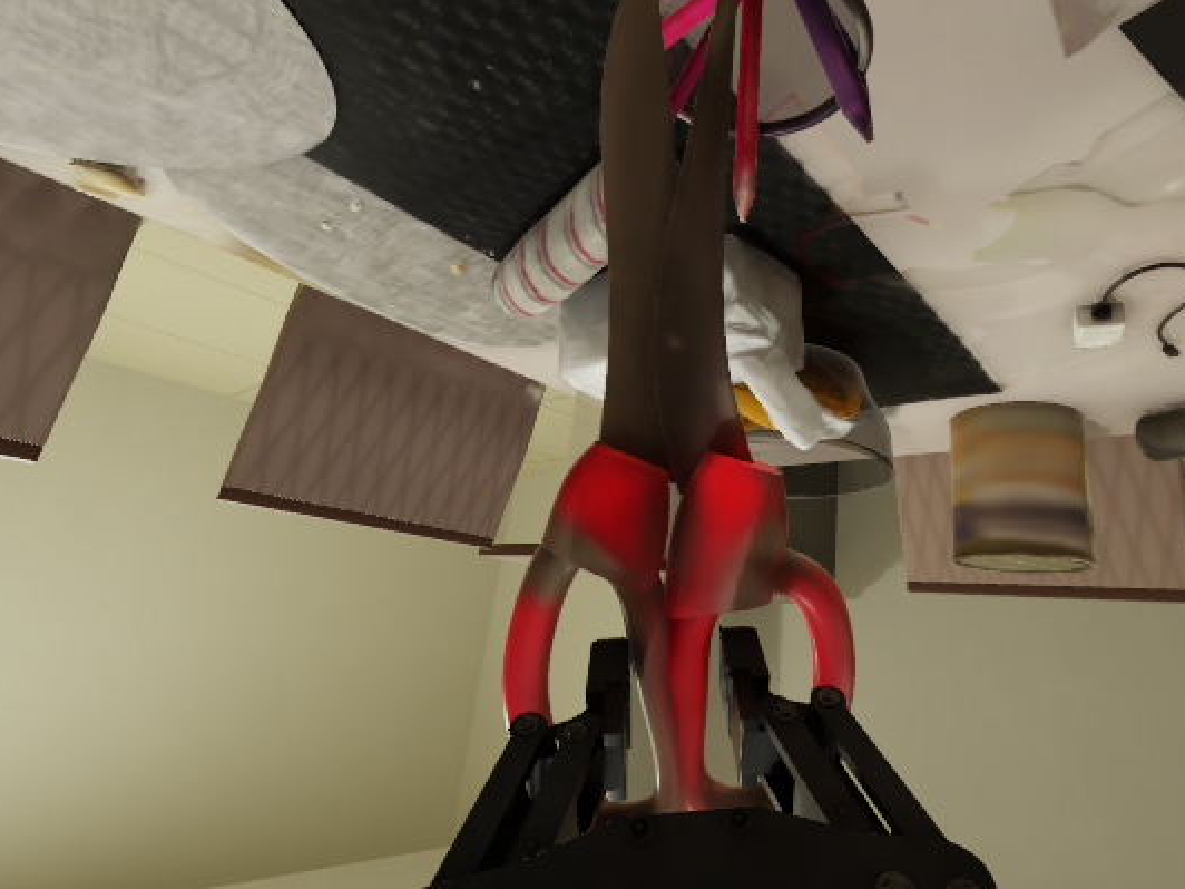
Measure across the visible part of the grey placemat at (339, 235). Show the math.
Actual size ≈ 35.4 cm
Endpoints: (217, 169), (542, 347)
Size in the image = √((542 − 217)² + (347 − 169)²) = 371 px
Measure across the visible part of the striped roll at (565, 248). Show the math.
Actual size ≈ 5.5 cm
Endpoints: (539, 222), (592, 275)
Size in the image = √((592 − 539)² + (275 − 222)²) = 75 px
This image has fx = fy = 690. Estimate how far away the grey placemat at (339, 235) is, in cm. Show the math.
Depth = focal length × actual size / size in the image = 690 × 35.4 / 371 = 65.8 cm
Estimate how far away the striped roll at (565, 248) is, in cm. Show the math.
Depth = focal length × actual size / size in the image = 690 × 5.5 / 75 = 50.6 cm
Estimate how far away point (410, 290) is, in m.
0.719
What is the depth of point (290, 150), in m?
0.504
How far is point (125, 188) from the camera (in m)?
0.560
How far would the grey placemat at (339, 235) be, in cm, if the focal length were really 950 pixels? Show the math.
Depth = focal length × actual size / size in the image = 950 × 35.4 / 371 = 90.6 cm
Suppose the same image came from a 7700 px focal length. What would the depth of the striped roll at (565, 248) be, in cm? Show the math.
Depth = focal length × actual size / size in the image = 7700 × 5.5 / 75 = 564.7 cm
